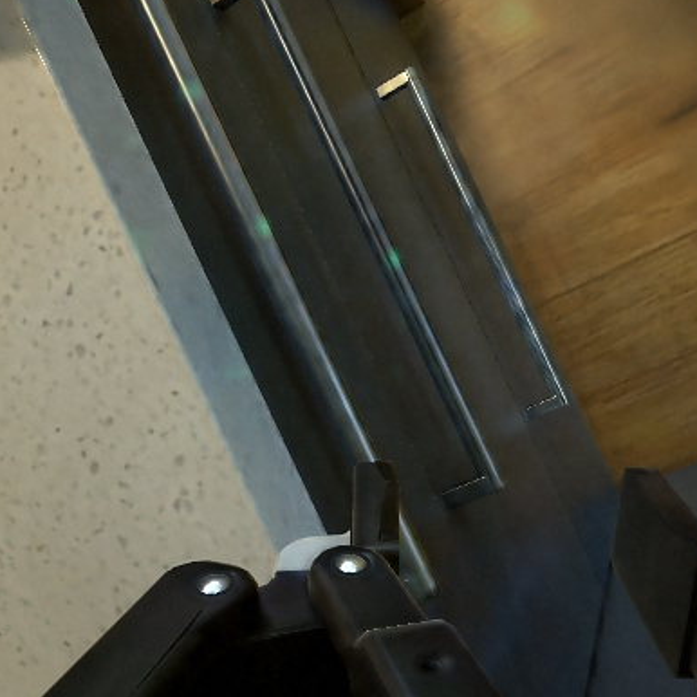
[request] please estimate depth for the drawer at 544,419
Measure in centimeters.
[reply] About 82.8 centimeters.
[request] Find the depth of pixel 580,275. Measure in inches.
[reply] It's 43.1 inches away.
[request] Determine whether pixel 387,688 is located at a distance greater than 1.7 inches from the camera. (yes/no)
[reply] Yes
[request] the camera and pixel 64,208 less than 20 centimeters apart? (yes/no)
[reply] No
